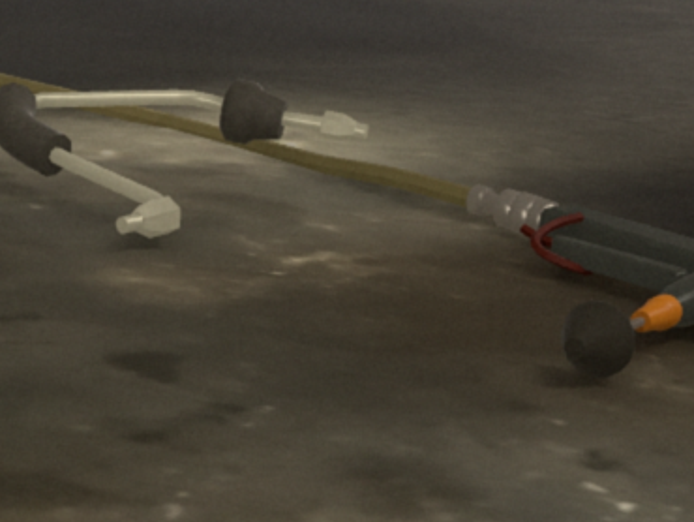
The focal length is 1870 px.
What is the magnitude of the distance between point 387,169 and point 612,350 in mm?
317

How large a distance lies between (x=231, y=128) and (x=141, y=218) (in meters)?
0.16

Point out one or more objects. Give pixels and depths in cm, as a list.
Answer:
- yellow air hose (432,188): 98.2 cm
- white tube (259,107): 99.5 cm

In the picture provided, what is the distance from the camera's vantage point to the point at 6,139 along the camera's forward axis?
92.7 cm

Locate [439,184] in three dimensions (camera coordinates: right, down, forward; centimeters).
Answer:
(4.9, -4.0, 98.1)

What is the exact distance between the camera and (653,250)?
87.5cm

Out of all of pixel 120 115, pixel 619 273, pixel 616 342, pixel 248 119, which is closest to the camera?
pixel 616 342

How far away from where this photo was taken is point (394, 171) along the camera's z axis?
100.2cm

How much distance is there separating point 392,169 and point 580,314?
0.30 meters

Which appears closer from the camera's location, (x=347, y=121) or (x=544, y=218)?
(x=544, y=218)

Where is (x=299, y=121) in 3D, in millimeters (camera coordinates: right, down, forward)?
(-26, -75, 1003)

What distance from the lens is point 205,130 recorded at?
3.602 feet

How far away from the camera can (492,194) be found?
3.148 ft

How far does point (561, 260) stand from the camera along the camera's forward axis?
0.86m

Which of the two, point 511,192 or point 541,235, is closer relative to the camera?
point 541,235

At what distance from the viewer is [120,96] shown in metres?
0.99

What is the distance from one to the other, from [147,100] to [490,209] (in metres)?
0.20

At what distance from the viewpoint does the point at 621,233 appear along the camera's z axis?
889 millimetres
